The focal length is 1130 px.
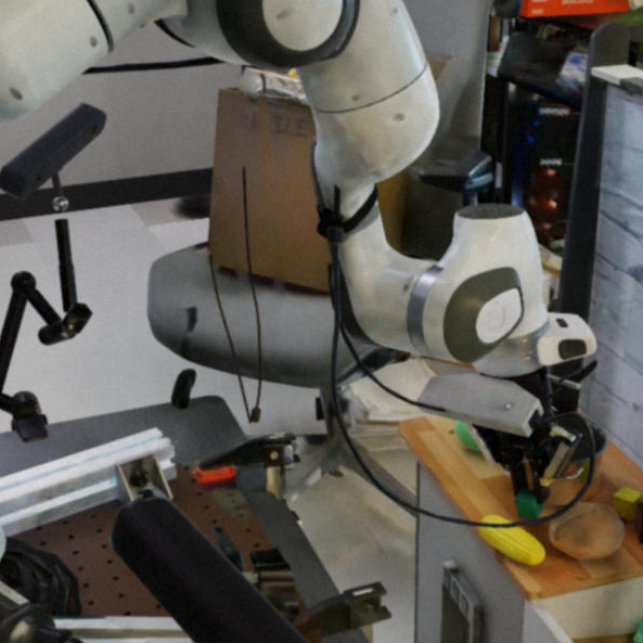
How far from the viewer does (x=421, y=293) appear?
1102 mm

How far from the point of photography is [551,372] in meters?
1.512

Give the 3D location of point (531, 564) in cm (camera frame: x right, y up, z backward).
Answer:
(22.7, -26.2, -121.5)

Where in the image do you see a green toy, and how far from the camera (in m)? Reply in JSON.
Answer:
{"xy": [526, 503], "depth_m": 1.282}

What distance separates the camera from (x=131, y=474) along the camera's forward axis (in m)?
1.070

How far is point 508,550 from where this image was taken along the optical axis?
123.0 cm

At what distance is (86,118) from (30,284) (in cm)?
19.3

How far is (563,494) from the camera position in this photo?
4.345ft

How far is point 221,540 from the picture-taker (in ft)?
2.110

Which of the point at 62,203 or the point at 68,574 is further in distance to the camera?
the point at 62,203

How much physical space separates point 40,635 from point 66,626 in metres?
0.045

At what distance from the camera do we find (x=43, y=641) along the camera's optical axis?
31.57 inches

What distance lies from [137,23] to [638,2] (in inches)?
68.72

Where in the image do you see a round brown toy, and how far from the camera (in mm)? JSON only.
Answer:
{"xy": [606, 532], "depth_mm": 1202}

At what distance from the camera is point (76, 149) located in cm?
122.9

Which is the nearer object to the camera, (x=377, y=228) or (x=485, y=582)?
(x=377, y=228)

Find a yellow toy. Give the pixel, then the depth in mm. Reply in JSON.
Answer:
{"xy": [515, 545], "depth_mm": 1222}

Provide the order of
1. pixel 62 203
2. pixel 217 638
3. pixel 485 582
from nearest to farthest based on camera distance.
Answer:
pixel 217 638 → pixel 62 203 → pixel 485 582

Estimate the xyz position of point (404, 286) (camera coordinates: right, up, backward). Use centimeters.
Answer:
(8.3, 3.4, -111.8)

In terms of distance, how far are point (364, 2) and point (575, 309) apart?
2.248 feet
